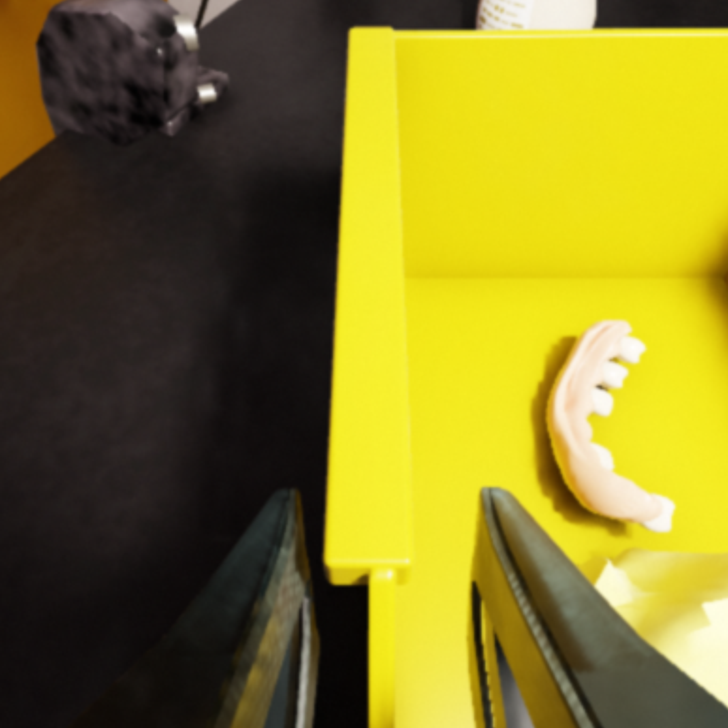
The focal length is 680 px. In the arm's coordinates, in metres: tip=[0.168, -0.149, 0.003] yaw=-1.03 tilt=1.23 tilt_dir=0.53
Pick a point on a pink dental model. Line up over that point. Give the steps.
Pink dental model: at (565, 409)
Where the gripper would land: (380, 640)
Offset right in the picture ≈ 0.046 m
Offset up in the picture ≈ 0.052 m
Picture right, in the arm's axes = (cos(yaw), sin(yaw)) = (cos(-1.03), sin(-1.03)) = (0.515, -0.857)
Picture up, in the arm's axes = (-sin(yaw), cos(yaw)) = (0.857, 0.515)
Move = offset right * picture right + offset up * picture up = 0.046 * (0.515, -0.857) + 0.052 * (0.857, 0.515) = (0.068, -0.013) m
Goal = tip + move = (0.168, -0.149) + (0.068, -0.013) = (0.236, -0.162) m
Distance to move = sqrt(0.068^2 + (-0.013)^2) = 0.069 m
Lined up before the move (within 0.02 m)? 0.069 >= 0.02, so no
